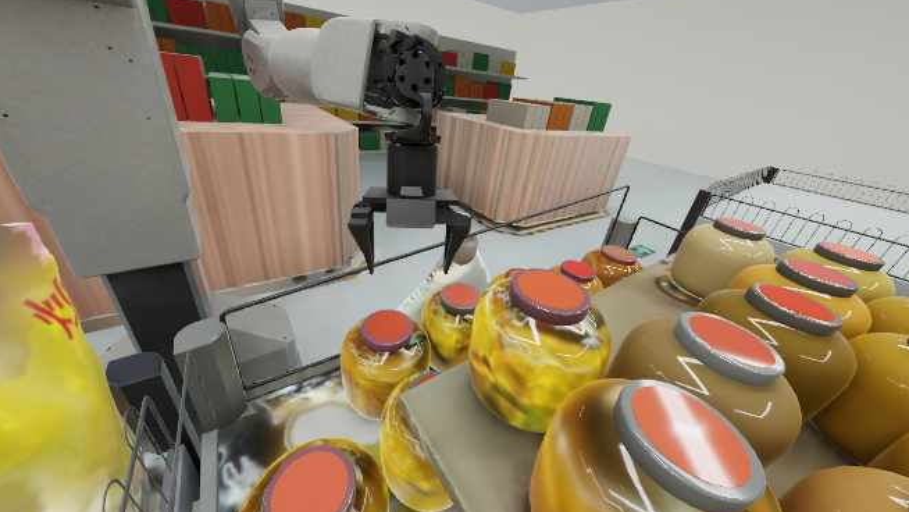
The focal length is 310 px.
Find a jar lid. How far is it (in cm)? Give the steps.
Pixel: (396, 337)
Edges: (361, 330), (412, 330)
Apparent span = 412 - 361 = 51 px
Physical span ~ 7.0 cm
Depth = focal length * physical span / apparent span = 310 * 7.0 / 51 = 42.5 cm
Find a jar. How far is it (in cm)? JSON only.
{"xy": [555, 363], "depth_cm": 25.3}
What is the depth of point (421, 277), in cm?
200.8
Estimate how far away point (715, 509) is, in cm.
15.1
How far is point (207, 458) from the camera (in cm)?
38.6
